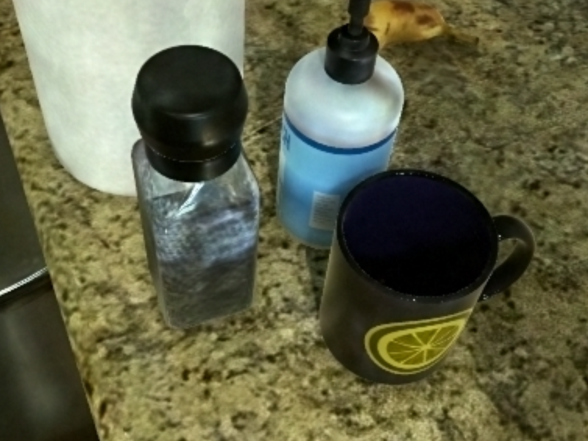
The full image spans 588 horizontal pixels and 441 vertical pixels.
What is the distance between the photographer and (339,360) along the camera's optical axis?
1.470 feet

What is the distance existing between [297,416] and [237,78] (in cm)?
19.9

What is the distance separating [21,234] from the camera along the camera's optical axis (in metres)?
0.854

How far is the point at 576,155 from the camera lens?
0.563 metres

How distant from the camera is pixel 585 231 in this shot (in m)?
0.522

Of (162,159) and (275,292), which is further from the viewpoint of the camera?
(275,292)

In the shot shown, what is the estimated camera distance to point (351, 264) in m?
0.376

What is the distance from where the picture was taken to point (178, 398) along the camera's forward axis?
1.420ft

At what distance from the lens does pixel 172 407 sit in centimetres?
42.9

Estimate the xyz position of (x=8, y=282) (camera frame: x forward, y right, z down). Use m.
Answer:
(0.818, -0.305, 0.066)

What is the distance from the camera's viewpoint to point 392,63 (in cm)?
60.8

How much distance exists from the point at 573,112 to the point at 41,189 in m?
0.397

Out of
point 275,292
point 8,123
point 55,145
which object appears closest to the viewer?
point 275,292

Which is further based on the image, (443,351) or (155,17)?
(443,351)

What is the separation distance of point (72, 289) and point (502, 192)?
297 millimetres

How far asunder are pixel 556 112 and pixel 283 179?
24.6cm

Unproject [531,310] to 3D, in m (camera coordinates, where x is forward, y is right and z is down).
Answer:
(0.482, 0.149, 0.057)
